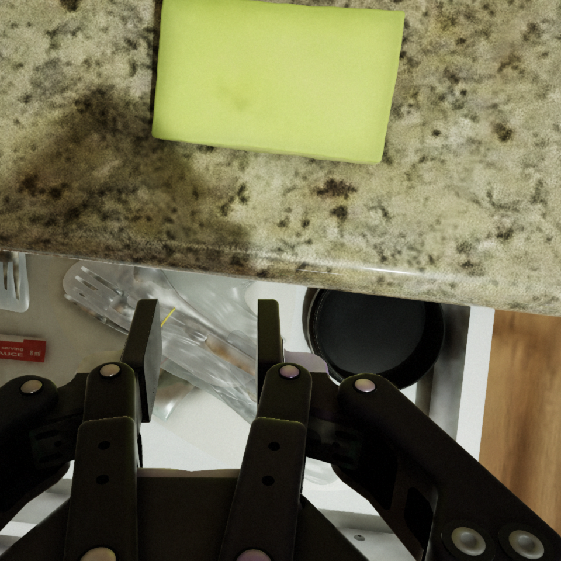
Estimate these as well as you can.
In the wrist cam, what up/down offset separates the end effector's pointing axis from the red sachet located at column 30, row 352? (in inches) Answer in a sentence.
The red sachet located at column 30, row 352 is 5.3 inches down.
Quick one: fingertip distance to the yellow sponge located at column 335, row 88? (in inches) Tell me briefly.
Approximately 5.5 inches.
Does the extended centerline of the gripper come within 1.4 inches of point column 82, row 109?
no
How far should the fingers shift up or down, in the wrist frame, to be in line with point column 337, row 28? (in inches) Tell me briefly.
A correction of 3.4 inches up.
How far is the red sachet located at column 30, row 352 beyond where the jaws currently end, along the gripper axis? (in inches) Tell me briefly.
About 7.0 inches.
How far forward, along the gripper's axis, is point column 82, row 109 from the tips of the jaws? (in inches) Tell me briefly.
5.5 inches ahead.
What is the vertical displacement of point column 364, row 184 from the gripper axis in the tool frame? (in inches) Tell me briefly.
0.4 inches up.
